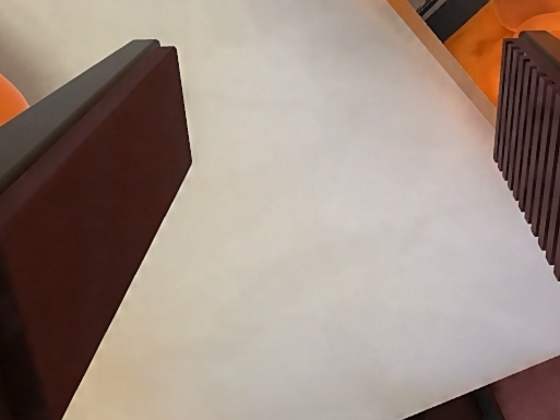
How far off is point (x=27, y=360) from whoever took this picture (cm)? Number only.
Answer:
6.4
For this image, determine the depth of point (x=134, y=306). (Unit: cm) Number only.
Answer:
24.5
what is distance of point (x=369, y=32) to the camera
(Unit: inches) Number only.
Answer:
6.5
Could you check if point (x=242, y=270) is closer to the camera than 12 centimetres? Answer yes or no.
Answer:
no
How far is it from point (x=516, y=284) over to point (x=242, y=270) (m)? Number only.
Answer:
0.084
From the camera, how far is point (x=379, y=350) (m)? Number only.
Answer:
0.224
